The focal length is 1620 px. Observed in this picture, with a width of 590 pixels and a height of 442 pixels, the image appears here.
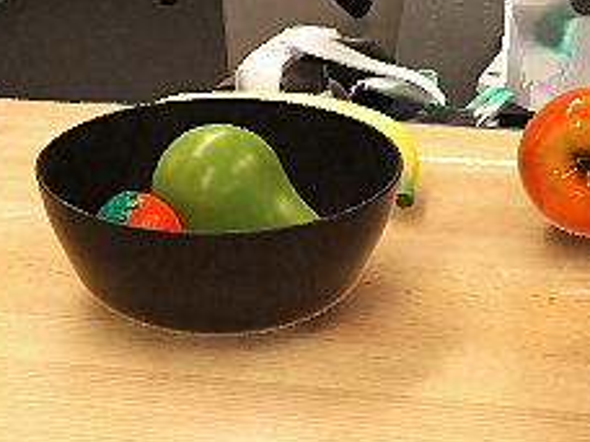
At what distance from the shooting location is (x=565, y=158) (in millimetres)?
808

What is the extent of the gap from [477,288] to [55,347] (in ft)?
0.674

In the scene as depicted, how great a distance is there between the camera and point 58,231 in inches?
28.65

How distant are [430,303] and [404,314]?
0.055 ft

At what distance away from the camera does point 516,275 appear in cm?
79.8

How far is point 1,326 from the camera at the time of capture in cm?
74.3

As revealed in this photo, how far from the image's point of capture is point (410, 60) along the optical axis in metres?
1.490

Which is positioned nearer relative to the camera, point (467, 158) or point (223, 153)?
point (223, 153)

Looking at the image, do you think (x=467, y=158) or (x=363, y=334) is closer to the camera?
(x=363, y=334)

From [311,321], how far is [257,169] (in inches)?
3.11

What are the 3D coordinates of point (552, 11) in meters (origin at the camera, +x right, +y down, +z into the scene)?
(0.200, -0.162, 1.282)

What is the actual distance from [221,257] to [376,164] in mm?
133

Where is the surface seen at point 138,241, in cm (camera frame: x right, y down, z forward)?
(-6.7, 0.9, 68.9)

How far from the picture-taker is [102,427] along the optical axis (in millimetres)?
663

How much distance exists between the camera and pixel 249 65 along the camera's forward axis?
50.24 inches

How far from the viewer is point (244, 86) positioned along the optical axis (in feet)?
4.138
